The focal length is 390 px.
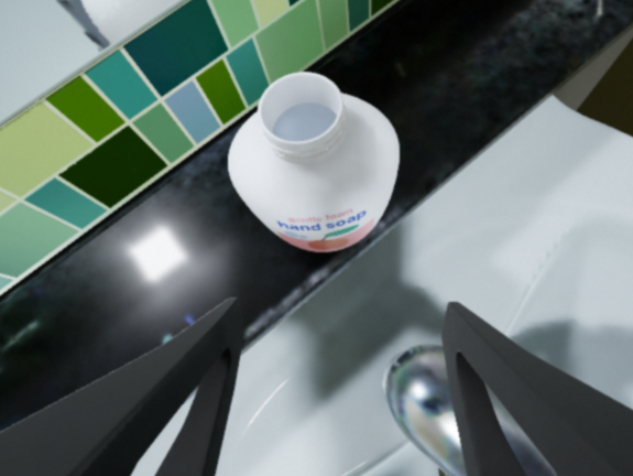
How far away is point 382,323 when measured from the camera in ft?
0.97

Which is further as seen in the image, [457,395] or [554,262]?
[554,262]

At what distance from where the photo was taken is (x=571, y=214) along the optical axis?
11.99 inches

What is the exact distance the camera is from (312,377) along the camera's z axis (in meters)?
0.29

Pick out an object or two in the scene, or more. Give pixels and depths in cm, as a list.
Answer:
- white soap bottle (350, 160): 16.7 cm

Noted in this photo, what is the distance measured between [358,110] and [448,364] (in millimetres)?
115

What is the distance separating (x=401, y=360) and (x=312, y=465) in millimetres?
141

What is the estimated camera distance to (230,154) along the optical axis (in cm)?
18.6

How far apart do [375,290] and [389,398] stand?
12.2 centimetres

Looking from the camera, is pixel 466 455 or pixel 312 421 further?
pixel 312 421

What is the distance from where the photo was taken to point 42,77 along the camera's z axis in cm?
17.6

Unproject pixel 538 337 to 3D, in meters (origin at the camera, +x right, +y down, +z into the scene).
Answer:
(0.227, 0.102, 0.381)

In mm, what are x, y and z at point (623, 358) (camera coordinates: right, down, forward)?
(290, 114, 348)

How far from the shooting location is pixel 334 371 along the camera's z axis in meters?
0.29

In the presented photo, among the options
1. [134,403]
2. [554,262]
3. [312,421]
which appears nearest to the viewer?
[134,403]

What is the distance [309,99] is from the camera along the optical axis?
17.6 cm

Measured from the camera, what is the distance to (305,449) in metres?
0.28

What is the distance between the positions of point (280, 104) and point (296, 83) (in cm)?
1.2
